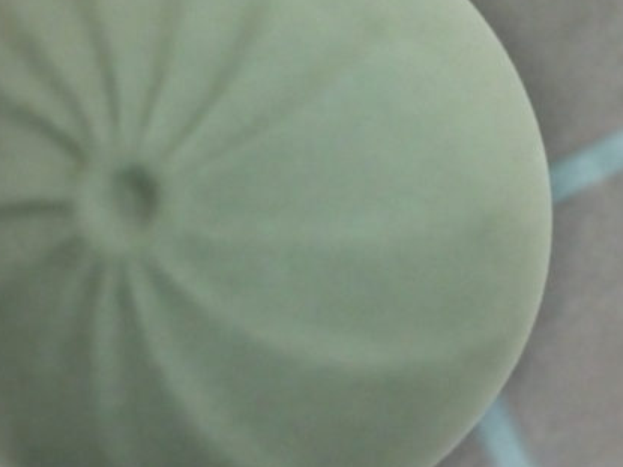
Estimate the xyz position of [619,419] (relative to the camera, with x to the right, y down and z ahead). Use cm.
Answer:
(2.8, 1.7, 13.6)

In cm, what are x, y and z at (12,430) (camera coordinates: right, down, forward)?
(-2.1, 1.3, 10.3)

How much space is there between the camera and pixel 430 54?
10.2 centimetres

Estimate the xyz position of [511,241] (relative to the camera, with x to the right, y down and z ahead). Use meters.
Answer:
(0.014, 0.001, 0.105)

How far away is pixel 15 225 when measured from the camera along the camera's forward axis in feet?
0.324

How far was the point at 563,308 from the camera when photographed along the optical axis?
0.135 meters

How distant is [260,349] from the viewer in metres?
0.097

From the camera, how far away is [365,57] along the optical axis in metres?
0.099

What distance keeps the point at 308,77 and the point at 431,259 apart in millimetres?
15

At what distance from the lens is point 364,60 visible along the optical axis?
3.89 inches

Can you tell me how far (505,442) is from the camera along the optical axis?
0.136 meters

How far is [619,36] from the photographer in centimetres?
13.2

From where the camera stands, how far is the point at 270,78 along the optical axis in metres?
0.097
